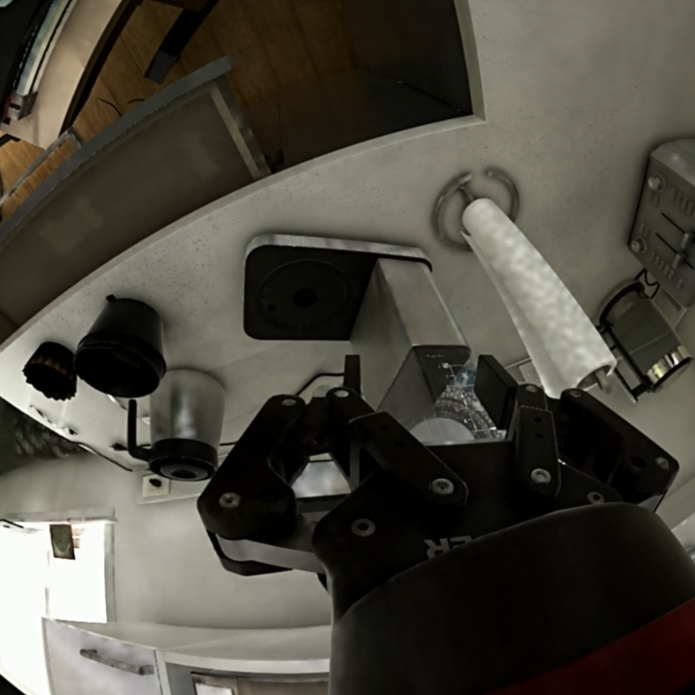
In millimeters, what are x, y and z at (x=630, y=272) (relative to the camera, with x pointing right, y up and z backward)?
(679, 179, -624)

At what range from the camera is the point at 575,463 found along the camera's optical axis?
109 mm

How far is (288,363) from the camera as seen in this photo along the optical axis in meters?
0.649

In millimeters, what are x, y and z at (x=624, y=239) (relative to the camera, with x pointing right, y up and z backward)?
(580, 225, -538)

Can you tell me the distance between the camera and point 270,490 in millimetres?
78

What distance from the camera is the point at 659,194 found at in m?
0.386

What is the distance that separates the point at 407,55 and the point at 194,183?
1.517ft

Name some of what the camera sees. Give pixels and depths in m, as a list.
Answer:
- metal paper towel holder (445, 194): 0.415 m
- white paper towel roll (532, 293): 0.325 m
- filter basket (139, 325): 0.427 m
- glass kettle (647, 329): 0.581 m

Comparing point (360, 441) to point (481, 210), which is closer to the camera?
point (360, 441)

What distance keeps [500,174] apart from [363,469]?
0.450m

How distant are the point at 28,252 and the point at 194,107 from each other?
1.504 feet

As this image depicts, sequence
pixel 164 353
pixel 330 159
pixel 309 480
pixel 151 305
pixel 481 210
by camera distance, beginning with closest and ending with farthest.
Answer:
1. pixel 309 480
2. pixel 330 159
3. pixel 481 210
4. pixel 151 305
5. pixel 164 353

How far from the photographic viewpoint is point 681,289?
0.417m

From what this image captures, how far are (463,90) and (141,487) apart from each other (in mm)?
1305

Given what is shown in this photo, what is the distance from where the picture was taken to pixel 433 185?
16.22 inches

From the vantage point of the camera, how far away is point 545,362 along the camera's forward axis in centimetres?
33.1

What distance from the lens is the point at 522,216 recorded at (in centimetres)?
47.0

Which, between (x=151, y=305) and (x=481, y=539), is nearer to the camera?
(x=481, y=539)
